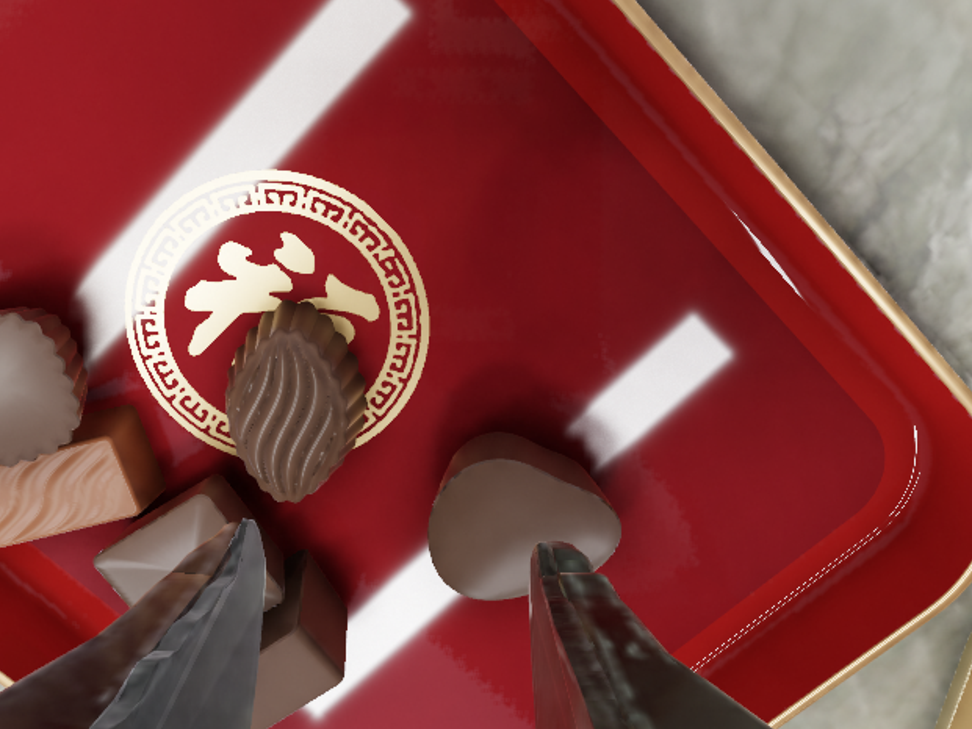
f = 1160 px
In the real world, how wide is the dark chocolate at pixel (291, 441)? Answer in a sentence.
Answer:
That'd be about 2.7 cm.
